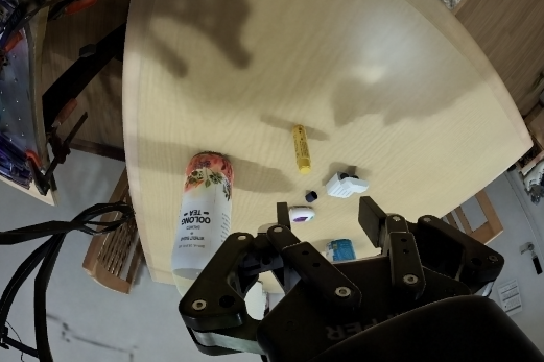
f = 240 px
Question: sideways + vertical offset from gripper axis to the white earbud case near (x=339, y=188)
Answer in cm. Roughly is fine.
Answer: Right 6 centimeters and down 5 centimeters

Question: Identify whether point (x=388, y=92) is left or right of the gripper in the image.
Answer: Right

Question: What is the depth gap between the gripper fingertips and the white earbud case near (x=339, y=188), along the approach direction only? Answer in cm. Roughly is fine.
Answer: 18 centimeters

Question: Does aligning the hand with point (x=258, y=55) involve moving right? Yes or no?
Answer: No

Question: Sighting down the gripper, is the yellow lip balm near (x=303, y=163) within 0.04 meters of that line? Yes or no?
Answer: Yes

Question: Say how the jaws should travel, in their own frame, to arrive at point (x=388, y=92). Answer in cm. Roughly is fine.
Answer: Right 10 centimeters, up 9 centimeters and forward 10 centimeters

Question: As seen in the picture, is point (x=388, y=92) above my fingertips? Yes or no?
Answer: Yes

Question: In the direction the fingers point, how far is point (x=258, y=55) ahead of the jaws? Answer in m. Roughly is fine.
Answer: 0.07 meters

